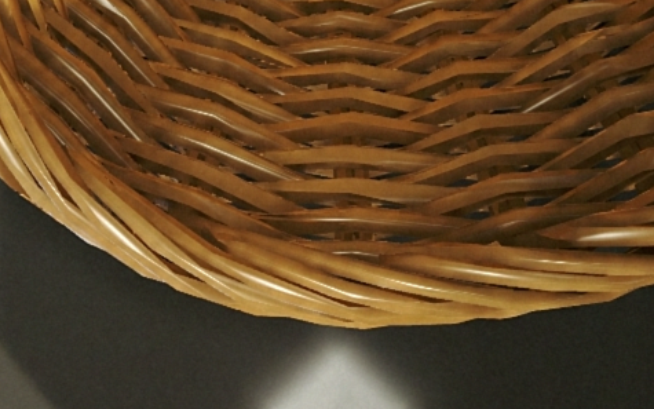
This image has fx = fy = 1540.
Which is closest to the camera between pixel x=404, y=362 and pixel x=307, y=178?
Pixel x=307, y=178 is closer to the camera.
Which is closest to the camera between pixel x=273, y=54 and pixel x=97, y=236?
Pixel x=97, y=236 is closer to the camera.
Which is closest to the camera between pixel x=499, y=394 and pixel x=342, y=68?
Pixel x=342, y=68 is closer to the camera.
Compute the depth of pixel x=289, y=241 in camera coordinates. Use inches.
6.9 in from the camera.
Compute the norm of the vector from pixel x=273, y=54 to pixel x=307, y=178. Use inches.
0.9 in
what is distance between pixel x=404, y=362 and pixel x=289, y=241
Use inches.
I get 2.8 in.
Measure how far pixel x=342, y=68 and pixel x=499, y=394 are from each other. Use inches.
2.8 in
